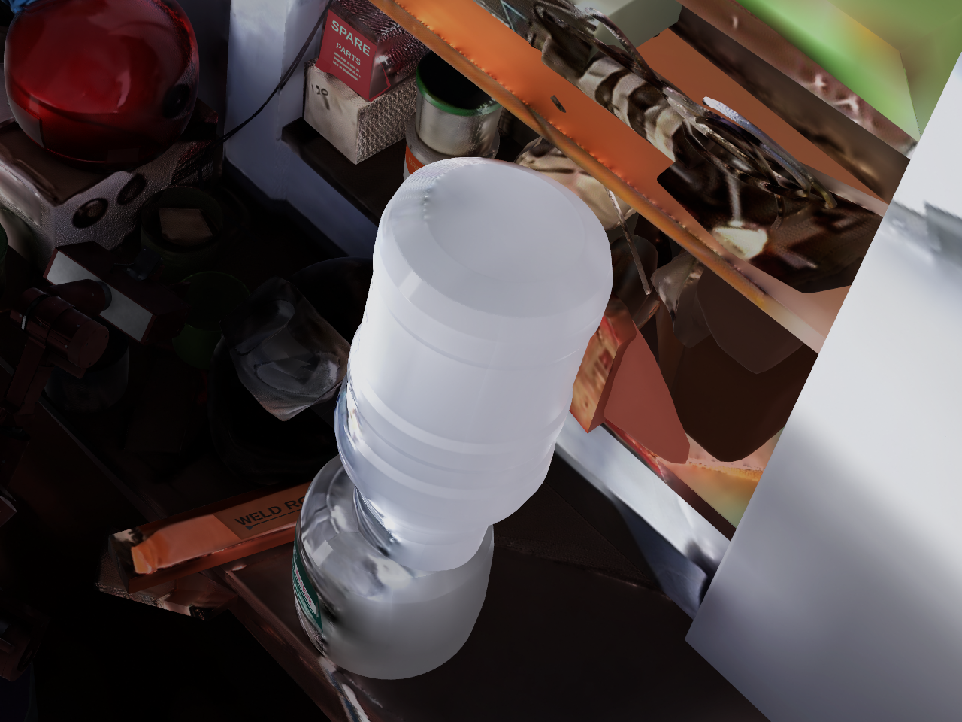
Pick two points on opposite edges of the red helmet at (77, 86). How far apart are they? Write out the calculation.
True size: about 24.2 cm
Edges: (5, 86), (198, 86)
Apparent size = 198 - 5 = 193 px
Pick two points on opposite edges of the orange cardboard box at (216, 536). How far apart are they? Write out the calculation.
True size: about 7.5 cm
Edges: (207, 504), (225, 563)
Apparent size = sqrt((225 - 207)^2 + (563 - 504)^2) = 62 px
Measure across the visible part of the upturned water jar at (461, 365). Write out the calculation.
True size: about 22.9 cm
Edges: (353, 338), (572, 393)
Apparent size = sqrt((572 - 353)^2 + (393 - 338)^2) = 226 px
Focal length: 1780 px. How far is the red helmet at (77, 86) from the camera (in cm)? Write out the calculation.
Depth = focal length * true size / apparent size = 1780 * 24.2 / 193 = 223.2 cm
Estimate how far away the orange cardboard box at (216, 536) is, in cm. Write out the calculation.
Depth = focal length * true size / apparent size = 1780 * 7.5 / 62 = 215.3 cm
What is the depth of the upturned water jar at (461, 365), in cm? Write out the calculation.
Depth = focal length * true size / apparent size = 1780 * 22.9 / 226 = 180.4 cm
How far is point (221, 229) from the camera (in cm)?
243.9
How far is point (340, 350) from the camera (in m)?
2.152
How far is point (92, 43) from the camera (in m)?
2.239
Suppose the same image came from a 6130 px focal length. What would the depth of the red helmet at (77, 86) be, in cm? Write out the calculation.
Depth = focal length * true size / apparent size = 6130 * 24.2 / 193 = 768.6 cm
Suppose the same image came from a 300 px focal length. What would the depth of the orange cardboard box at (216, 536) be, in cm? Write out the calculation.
Depth = focal length * true size / apparent size = 300 * 7.5 / 62 = 36.3 cm
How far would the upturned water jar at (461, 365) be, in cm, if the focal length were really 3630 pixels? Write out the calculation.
Depth = focal length * true size / apparent size = 3630 * 22.9 / 226 = 367.8 cm
